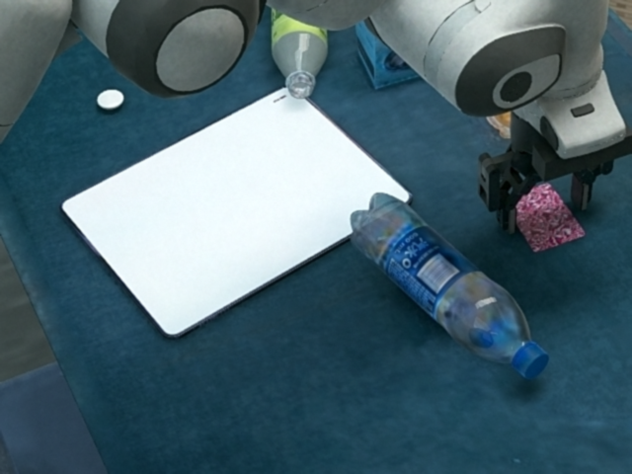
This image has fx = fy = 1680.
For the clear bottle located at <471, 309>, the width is 0.06 m.
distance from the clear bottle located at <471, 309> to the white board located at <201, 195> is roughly 0.34 m
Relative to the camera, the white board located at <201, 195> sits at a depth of 1.73 m.
